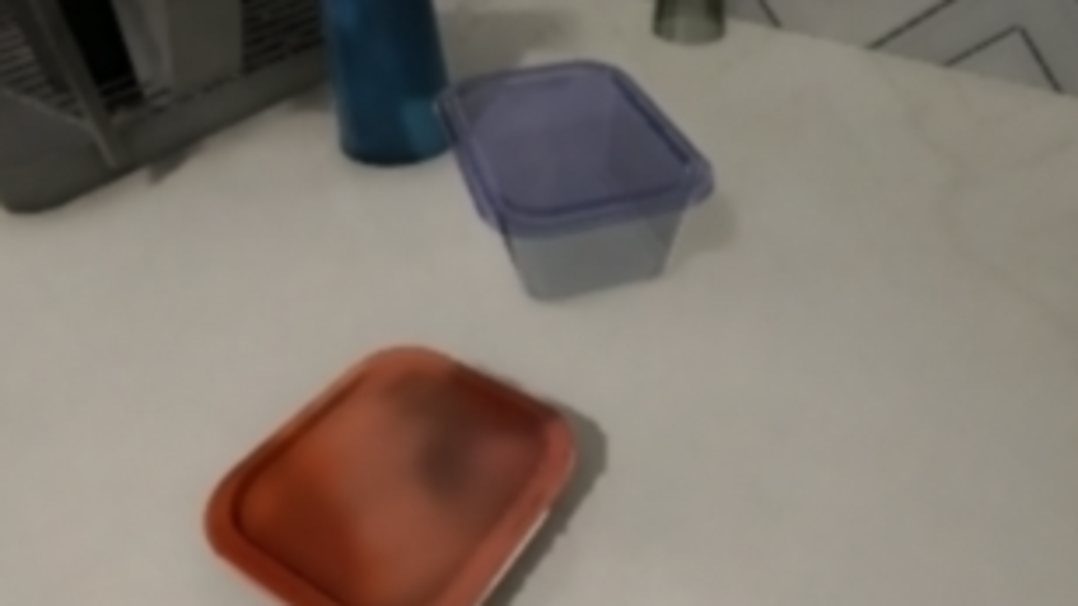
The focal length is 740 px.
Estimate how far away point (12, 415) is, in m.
0.316
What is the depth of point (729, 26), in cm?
67.5
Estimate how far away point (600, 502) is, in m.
0.289
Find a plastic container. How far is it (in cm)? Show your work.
Location: (554, 267)
Opposite edges: (511, 269), (674, 247)
Apparent span = sqrt((674 - 511)^2 + (269 - 247)^2) = 164 px
Actual span: about 8.2 cm
Depth = focal length * actual span / apparent span = 740 * 8.2 / 164 = 37.0 cm
